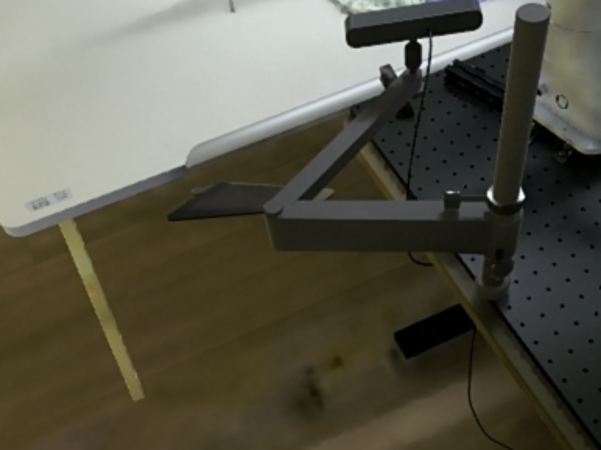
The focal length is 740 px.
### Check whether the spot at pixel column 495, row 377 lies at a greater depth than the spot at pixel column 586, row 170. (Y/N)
Y

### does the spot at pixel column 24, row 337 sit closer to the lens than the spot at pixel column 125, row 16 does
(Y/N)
N

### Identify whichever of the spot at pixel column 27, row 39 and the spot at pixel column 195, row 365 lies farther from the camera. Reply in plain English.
The spot at pixel column 195, row 365, it's more distant.

